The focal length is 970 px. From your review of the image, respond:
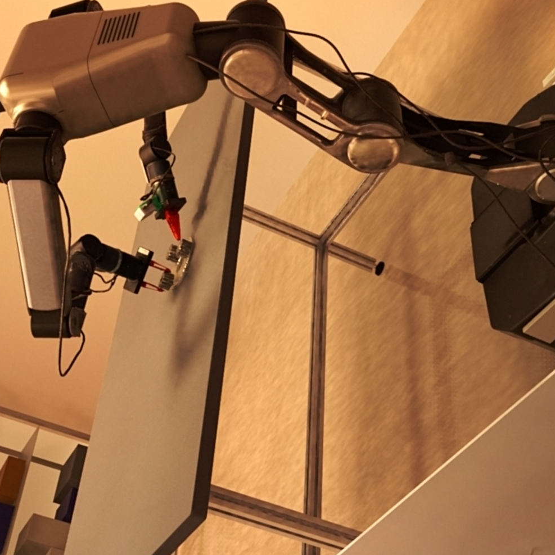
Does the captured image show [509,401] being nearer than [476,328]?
Yes

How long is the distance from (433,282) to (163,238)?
0.923m

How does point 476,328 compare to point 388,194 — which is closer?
point 476,328

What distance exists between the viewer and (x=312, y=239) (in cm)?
346.2

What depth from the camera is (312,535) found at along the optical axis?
1.877m

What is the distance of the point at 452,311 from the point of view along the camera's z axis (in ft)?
9.721

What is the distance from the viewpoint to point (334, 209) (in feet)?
13.987

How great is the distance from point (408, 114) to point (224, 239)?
1.561 ft

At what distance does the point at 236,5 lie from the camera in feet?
6.341

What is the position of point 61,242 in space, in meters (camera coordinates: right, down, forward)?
(-0.423, -0.068, 1.899)

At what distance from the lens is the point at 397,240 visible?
3.526 m

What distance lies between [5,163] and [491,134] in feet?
3.308

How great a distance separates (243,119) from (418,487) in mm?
1428

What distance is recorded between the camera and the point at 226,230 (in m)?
2.124

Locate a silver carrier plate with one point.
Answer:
(178, 275)

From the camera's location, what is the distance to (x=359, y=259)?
3.519 meters

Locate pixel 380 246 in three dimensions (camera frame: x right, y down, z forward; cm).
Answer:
(38.7, -11.9, 365.4)

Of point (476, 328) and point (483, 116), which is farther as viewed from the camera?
point (483, 116)
